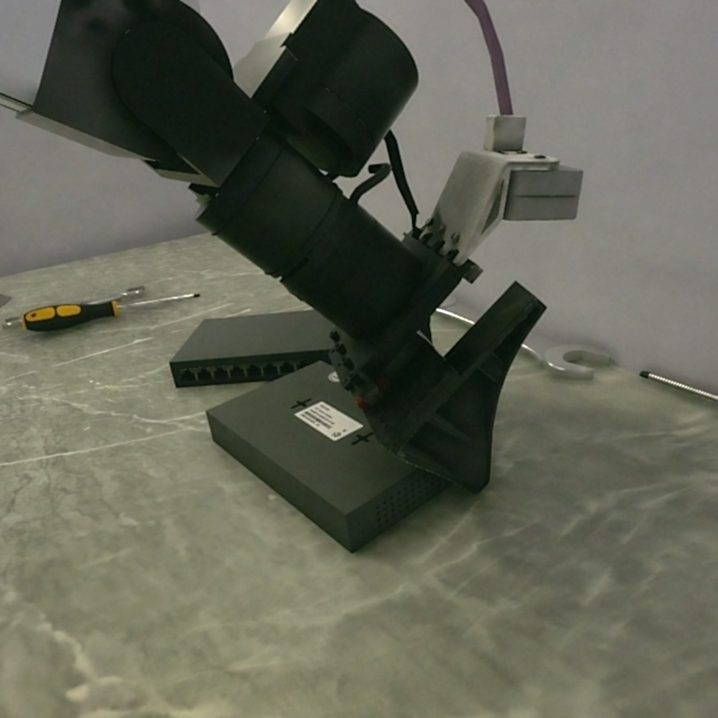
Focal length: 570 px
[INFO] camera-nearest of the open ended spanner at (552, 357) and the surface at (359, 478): The surface at (359, 478)
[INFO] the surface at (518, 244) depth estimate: 50.0 centimetres
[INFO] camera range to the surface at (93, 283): 84.6 centimetres
